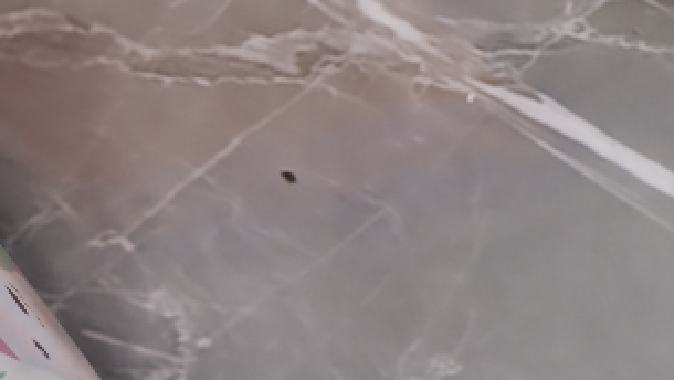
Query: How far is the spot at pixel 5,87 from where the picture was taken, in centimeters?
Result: Around 27.9 centimeters
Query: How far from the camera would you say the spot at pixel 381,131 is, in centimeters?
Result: Around 26.3 centimeters
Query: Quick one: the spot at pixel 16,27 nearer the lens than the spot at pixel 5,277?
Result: No
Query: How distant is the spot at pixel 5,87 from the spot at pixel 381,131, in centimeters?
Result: Around 8.7 centimeters
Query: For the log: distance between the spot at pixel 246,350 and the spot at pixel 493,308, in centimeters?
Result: Around 5.2 centimeters
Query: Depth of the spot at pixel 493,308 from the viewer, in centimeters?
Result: Around 24.8 centimeters
